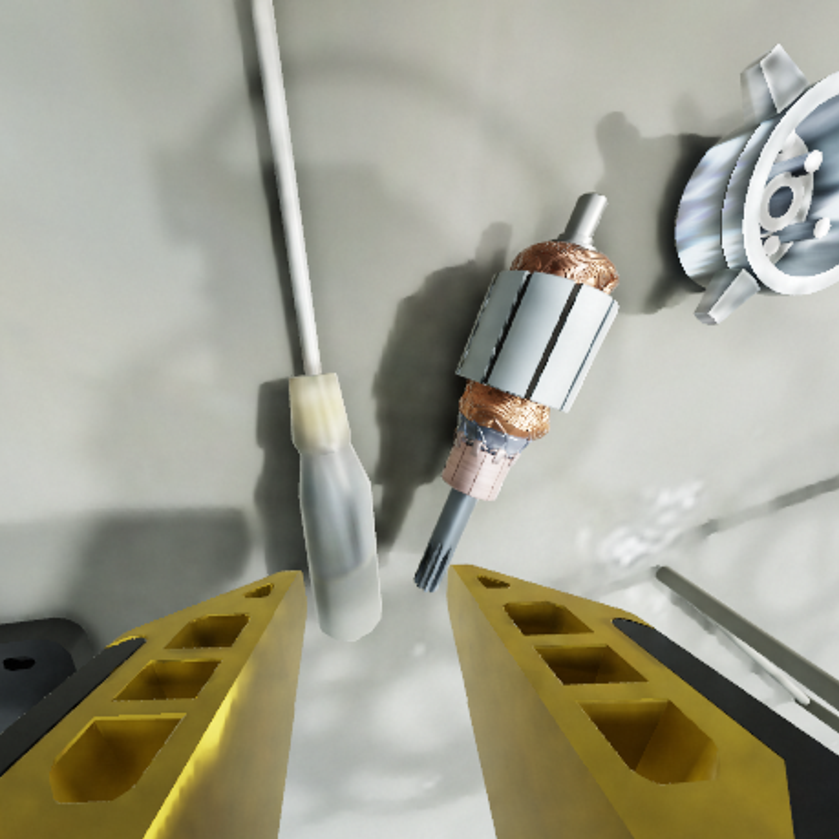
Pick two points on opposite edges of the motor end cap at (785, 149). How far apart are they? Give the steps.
True size ≈ 7.0 cm
Edges: (755, 58), (831, 285)
Size in pixels = √((831 - 755)² + (285 - 58)²) = 239 px
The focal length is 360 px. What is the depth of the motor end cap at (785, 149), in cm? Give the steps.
Distance from the camera = focal length · true size / size in pixels = 360 · 7.0 / 239 = 10.5 cm
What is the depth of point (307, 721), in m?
0.18
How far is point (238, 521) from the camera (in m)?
0.14
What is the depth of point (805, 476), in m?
0.18
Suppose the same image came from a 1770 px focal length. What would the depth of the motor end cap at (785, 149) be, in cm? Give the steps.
Distance from the camera = focal length · true size / size in pixels = 1770 · 7.0 / 239 = 51.8 cm
